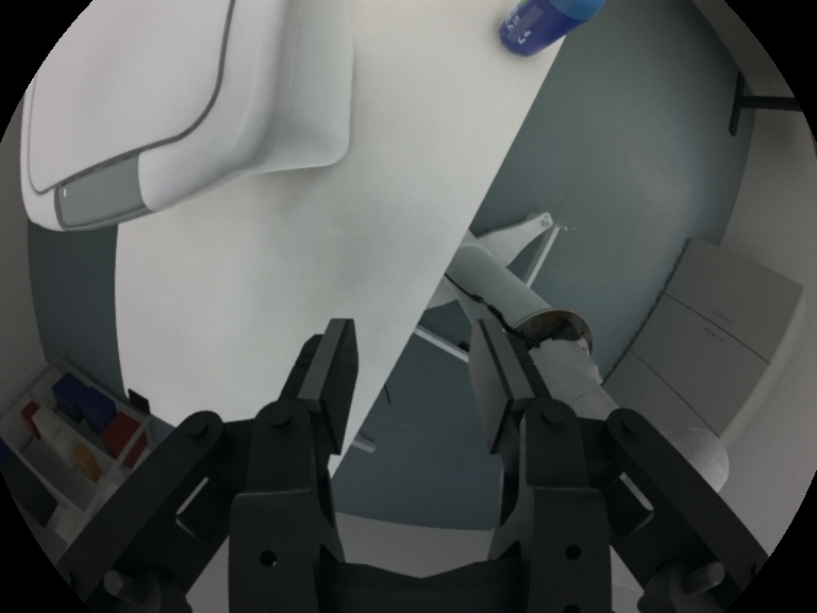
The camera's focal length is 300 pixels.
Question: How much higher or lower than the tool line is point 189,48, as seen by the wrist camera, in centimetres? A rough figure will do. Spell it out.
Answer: eleven centimetres up

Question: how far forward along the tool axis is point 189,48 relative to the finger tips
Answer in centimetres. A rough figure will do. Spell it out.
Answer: two centimetres

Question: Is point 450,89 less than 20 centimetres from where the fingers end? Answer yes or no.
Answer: no

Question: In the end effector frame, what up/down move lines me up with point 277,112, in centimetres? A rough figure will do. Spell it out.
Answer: eight centimetres up

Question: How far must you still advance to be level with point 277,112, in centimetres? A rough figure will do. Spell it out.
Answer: three centimetres

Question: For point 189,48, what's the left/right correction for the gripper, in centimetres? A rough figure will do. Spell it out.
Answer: eight centimetres to the left

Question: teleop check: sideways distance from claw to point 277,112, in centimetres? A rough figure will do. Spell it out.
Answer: five centimetres to the left

